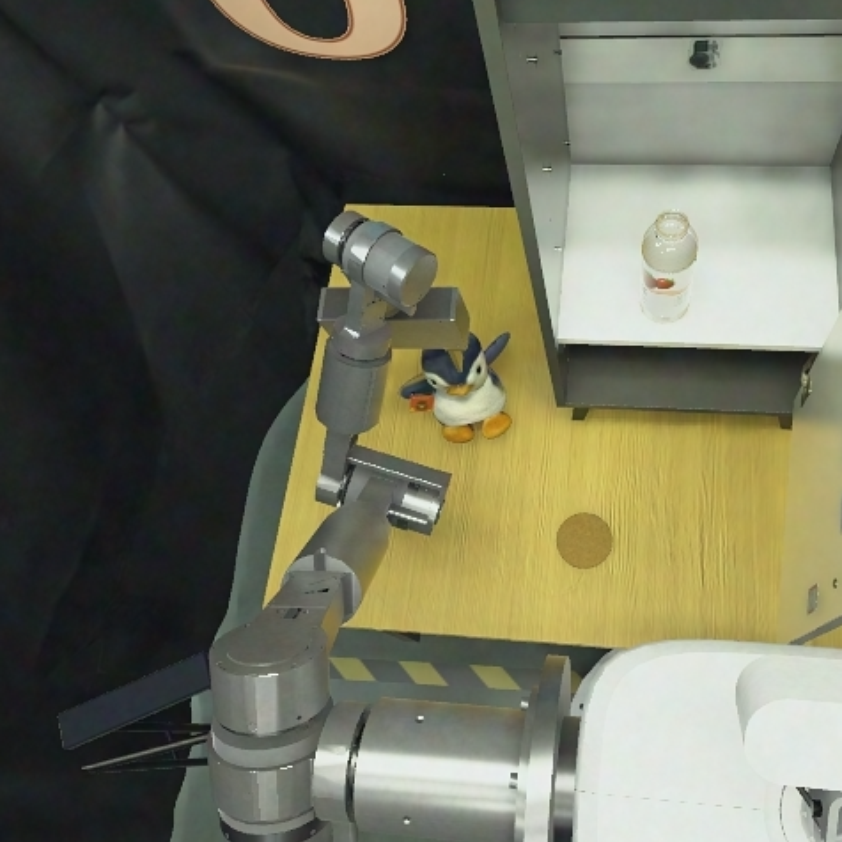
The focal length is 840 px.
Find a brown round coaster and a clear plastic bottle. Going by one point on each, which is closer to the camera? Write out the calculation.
Brown round coaster: at (585, 545), depth ≈ 133.7 cm
Clear plastic bottle: at (678, 270), depth ≈ 97.8 cm
Comparison: 97.8 < 133.7
Answer: clear plastic bottle
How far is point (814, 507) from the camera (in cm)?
99.1
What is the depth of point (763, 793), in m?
0.51
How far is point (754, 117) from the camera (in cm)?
110.7
